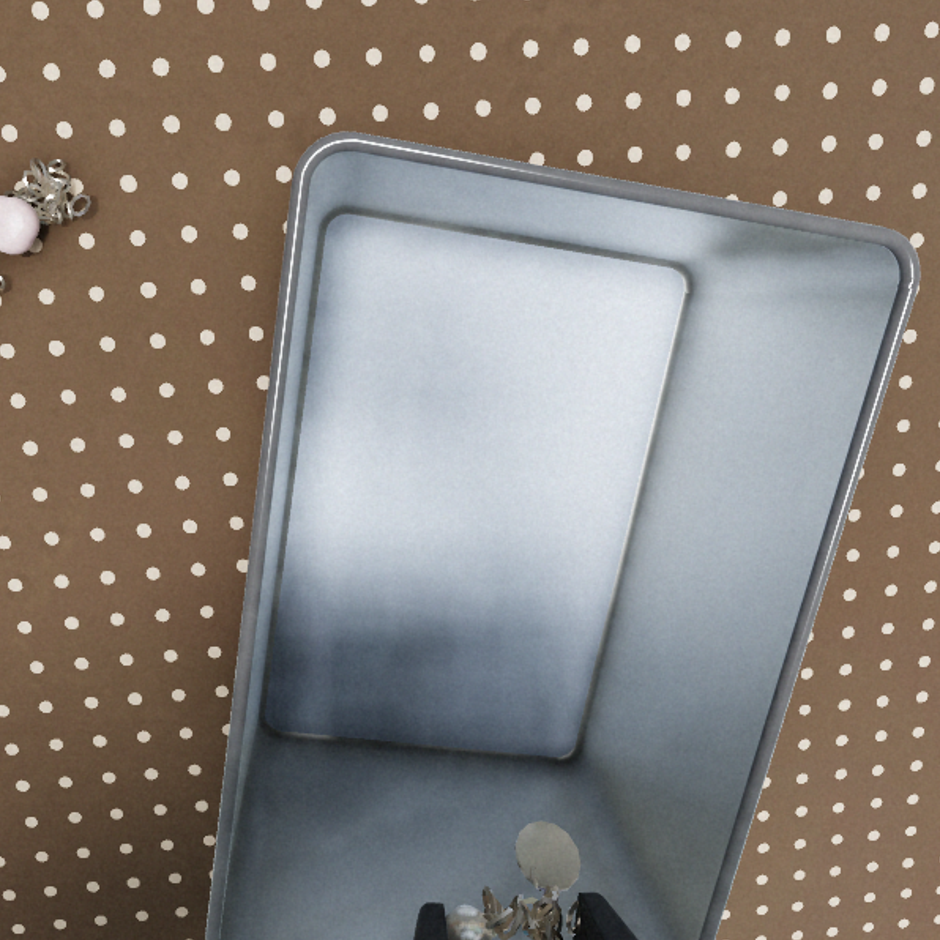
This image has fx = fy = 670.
Seen from the hand camera, aiming at the charm bracelet seen at (8, 218) calls for a shift up.
Compared with the jaws, the charm bracelet seen at (8, 218) is off to the left.
The distance separating point (494, 494) from the fingertips is 10.0 centimeters.
In the gripper's camera frame, the direction toward point (480, 207) is up.
